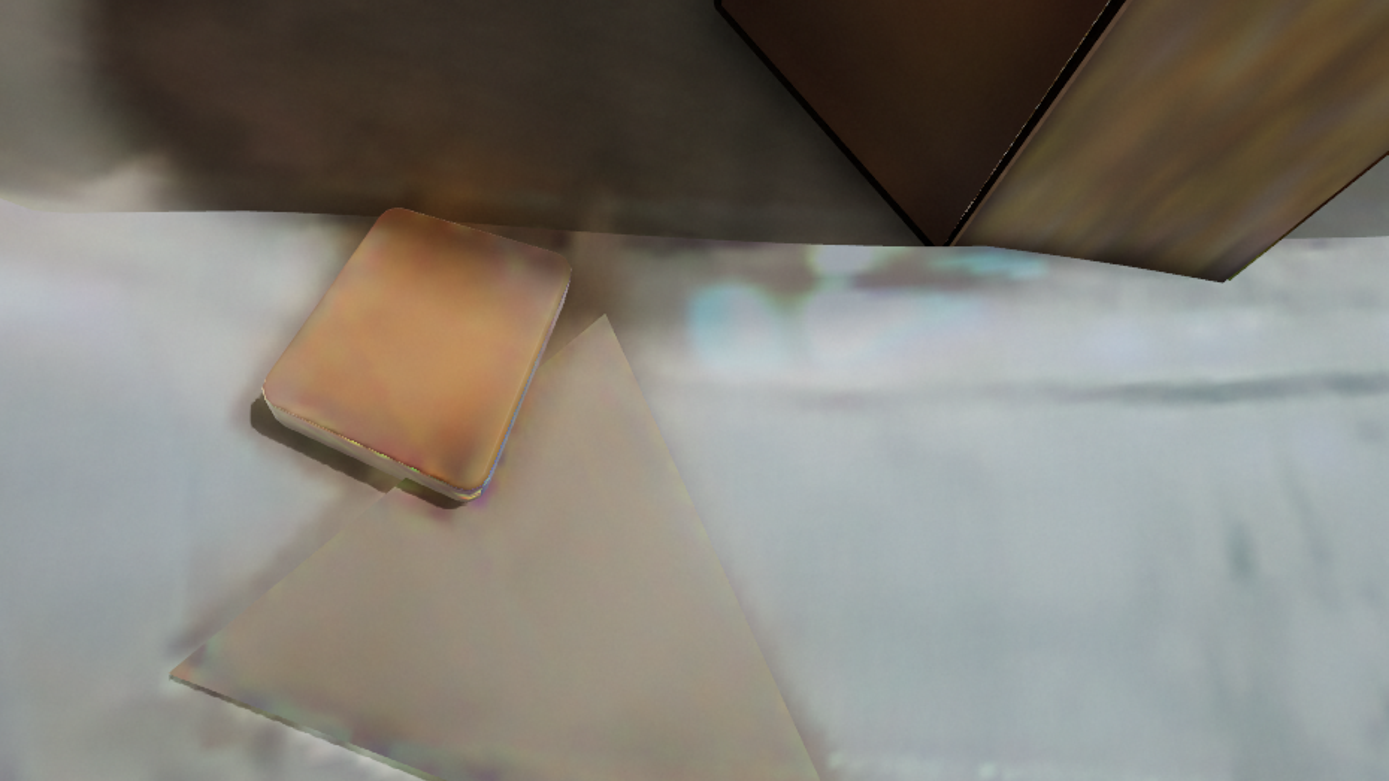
| the small orange block est. width | 3 centimetres |
